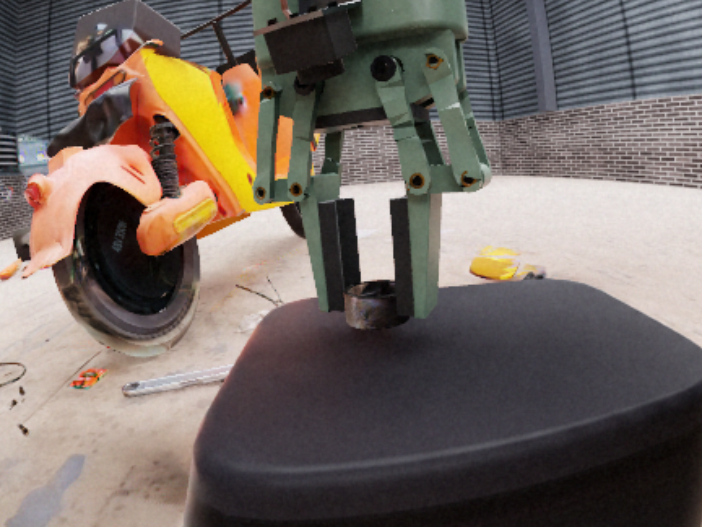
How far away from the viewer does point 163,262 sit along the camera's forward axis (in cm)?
78.9

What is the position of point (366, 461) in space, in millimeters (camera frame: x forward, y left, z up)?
(107, -4, -55)

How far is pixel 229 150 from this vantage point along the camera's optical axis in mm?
1018

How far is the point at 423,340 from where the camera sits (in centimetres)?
18.3

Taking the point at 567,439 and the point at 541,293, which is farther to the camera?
the point at 541,293

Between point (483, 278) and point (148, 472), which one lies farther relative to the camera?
point (483, 278)

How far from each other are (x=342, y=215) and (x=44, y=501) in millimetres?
468

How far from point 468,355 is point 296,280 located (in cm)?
104.8

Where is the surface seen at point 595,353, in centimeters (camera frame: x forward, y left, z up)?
(14.7, -10.0, -3.7)

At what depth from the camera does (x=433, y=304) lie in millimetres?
180

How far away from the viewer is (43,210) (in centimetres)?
55.1

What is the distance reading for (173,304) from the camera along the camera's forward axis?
793 mm

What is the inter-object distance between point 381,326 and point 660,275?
108.3cm

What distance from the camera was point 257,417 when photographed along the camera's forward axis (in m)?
0.133

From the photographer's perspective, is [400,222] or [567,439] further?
[400,222]

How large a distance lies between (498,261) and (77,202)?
40.91 inches

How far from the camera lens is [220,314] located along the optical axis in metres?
0.942
